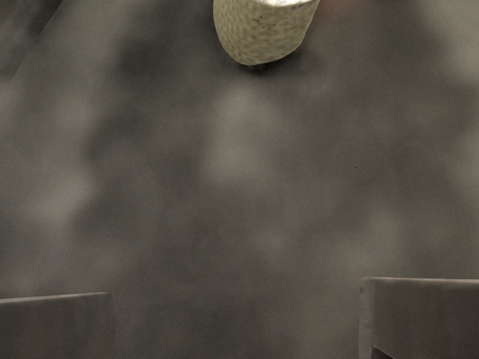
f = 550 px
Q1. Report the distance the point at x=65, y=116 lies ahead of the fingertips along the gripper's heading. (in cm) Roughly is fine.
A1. Approximately 10 centimetres

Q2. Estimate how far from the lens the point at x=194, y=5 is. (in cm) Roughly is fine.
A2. Approximately 20 centimetres

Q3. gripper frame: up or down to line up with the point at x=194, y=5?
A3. Up

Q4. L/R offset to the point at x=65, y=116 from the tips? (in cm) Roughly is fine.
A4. Left by 7 centimetres

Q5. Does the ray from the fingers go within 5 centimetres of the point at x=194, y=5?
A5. No

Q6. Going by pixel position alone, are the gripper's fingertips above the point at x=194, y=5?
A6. No

